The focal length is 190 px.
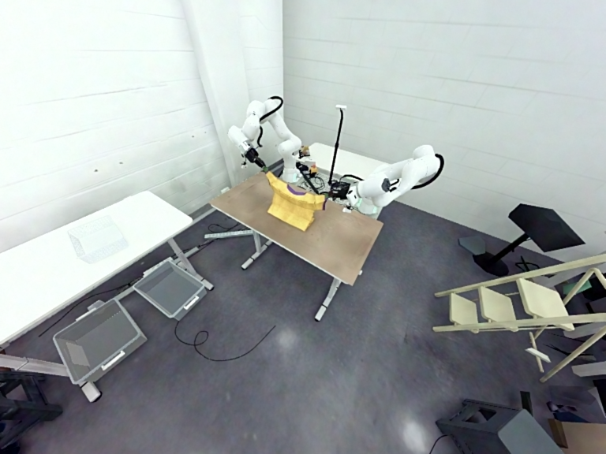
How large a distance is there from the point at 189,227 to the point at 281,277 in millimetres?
1418

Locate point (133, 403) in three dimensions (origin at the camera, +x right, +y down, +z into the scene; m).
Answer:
(-1.165, 1.214, 1.274)

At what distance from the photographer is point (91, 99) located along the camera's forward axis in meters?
1.385

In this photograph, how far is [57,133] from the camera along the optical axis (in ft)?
4.319

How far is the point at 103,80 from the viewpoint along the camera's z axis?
1400mm

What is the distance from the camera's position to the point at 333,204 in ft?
4.881

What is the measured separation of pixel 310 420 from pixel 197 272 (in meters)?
1.617

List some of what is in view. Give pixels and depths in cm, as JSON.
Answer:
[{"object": "box", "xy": [112, 323], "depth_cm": 159.6}, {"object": "stool", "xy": [20, 408], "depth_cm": 104.8}, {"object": "ladder", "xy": [489, 311], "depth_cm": 143.1}]

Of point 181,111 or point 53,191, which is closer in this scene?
point 53,191

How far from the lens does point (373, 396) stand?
4.518 feet

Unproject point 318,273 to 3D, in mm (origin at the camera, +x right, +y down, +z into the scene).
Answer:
(172, 516, 2068)

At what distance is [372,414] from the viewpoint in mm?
1307

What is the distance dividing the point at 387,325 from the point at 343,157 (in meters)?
1.885

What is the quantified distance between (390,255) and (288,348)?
61.72 inches

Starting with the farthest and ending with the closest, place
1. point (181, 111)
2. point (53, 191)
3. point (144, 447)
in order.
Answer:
point (181, 111) → point (53, 191) → point (144, 447)

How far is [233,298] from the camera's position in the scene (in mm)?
1814

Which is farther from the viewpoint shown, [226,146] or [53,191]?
[226,146]

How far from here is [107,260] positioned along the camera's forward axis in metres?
1.034
